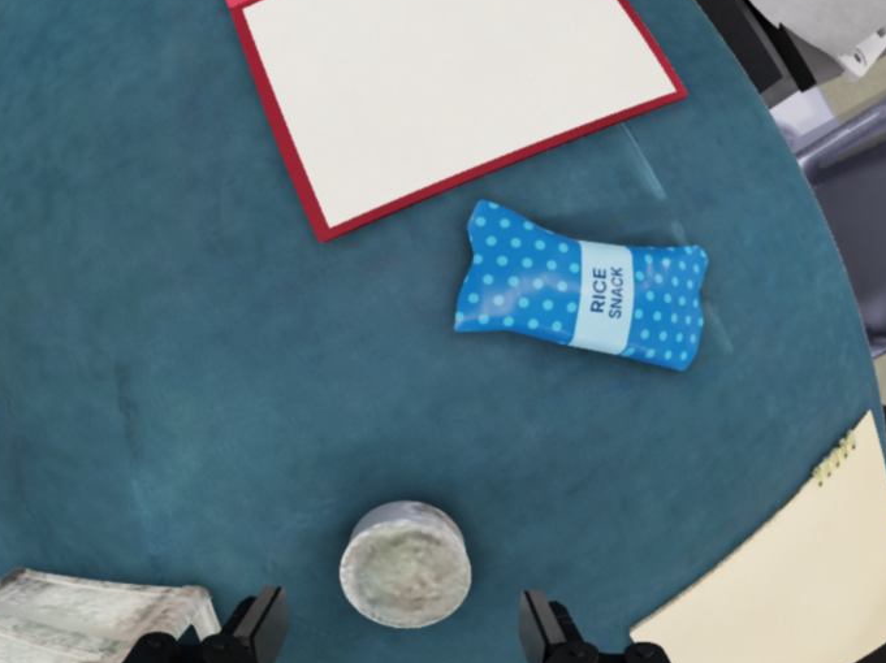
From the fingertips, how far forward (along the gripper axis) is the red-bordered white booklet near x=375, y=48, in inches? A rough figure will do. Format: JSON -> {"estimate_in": 2}
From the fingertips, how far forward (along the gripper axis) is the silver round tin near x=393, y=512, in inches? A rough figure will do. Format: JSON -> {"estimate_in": 2}
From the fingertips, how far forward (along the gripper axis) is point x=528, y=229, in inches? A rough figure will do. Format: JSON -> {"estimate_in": 2}
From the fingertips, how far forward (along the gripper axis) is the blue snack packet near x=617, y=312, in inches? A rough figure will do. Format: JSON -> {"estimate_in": 2}
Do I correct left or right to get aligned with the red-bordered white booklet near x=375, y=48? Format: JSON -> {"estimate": "left"}
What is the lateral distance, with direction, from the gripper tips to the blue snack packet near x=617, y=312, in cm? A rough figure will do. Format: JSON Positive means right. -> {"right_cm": 10}
